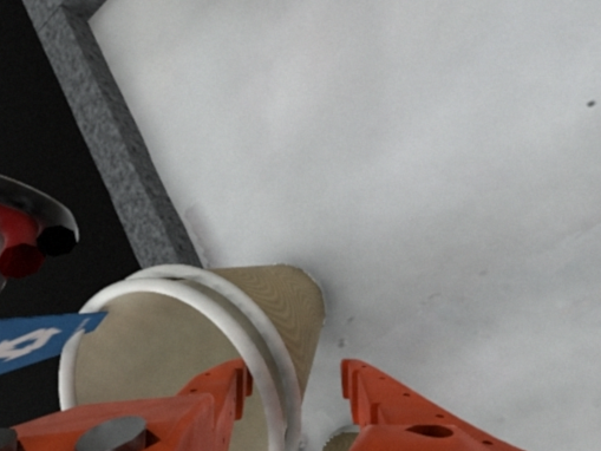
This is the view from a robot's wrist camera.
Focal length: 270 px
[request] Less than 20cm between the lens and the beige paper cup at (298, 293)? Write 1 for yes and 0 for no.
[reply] 1
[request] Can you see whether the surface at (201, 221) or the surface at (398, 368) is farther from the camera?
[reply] surface at (201, 221)
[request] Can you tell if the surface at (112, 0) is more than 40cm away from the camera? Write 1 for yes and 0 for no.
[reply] 0
